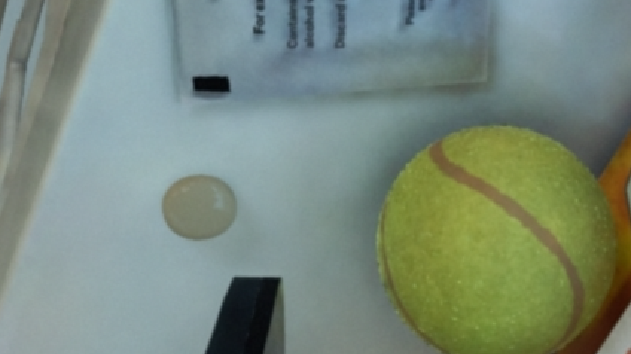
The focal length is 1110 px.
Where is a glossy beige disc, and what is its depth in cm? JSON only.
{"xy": [191, 198], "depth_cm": 29.0}
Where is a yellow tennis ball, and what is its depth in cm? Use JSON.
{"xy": [479, 240], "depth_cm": 26.2}
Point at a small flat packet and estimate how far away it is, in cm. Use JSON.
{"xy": [411, 5], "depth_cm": 28.1}
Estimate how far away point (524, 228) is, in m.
0.262
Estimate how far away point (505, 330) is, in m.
0.268
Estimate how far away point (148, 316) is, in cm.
31.7
